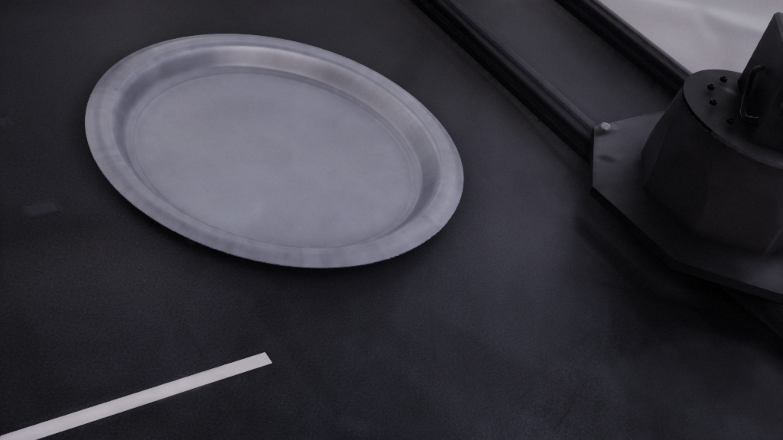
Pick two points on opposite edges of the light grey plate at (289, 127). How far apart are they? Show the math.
True size ≈ 25.8 cm
Edges: (87, 104), (461, 197)
Size in pixels = √((461 − 87)² + (197 − 104)²) = 385 px
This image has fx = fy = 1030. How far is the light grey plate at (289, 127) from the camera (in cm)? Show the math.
Distance from the camera = focal length × true size ÷ size in pixels = 1030 × 25.8 ÷ 385 = 69.0 cm
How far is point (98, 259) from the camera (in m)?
0.60
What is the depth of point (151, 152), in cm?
68.9
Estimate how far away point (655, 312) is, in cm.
69.8
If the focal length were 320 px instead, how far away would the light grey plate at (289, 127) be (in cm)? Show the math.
Distance from the camera = focal length × true size ÷ size in pixels = 320 × 25.8 ÷ 385 = 21.4 cm
